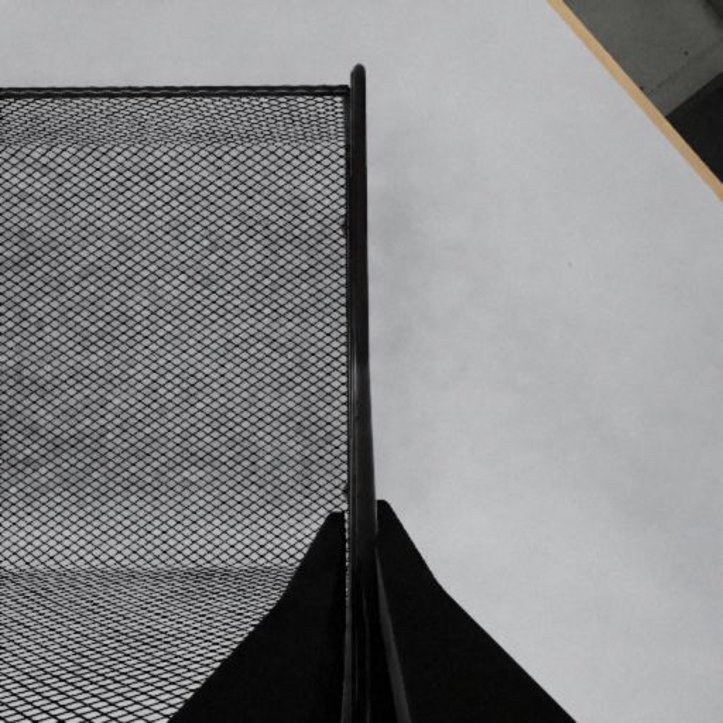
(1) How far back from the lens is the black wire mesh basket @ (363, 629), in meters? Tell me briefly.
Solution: 0.082 meters.
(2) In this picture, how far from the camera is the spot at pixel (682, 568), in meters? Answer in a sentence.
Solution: It's roughly 0.268 meters from the lens.
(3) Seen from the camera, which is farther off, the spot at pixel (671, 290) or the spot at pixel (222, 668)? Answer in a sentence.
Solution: The farther one is the spot at pixel (671, 290).
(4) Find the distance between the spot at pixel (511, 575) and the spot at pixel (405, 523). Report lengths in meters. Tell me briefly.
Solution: About 0.057 meters, straight-line.
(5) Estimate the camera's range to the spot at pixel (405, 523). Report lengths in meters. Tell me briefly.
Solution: Somewhere near 0.269 meters.
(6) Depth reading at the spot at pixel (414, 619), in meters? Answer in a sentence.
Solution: The depth is 0.066 meters.
